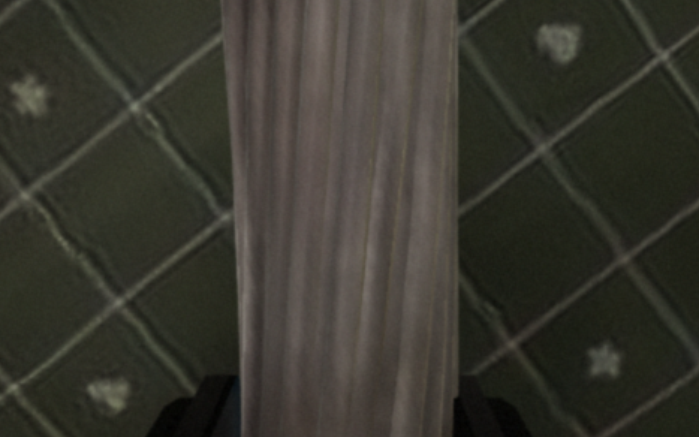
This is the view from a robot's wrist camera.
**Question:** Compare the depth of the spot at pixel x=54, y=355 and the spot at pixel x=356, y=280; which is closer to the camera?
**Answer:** the spot at pixel x=356, y=280

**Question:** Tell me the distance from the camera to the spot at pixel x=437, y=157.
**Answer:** 5.1 inches

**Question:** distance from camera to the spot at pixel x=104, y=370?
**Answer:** 10.8 inches

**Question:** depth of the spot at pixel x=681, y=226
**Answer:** 10.5 inches

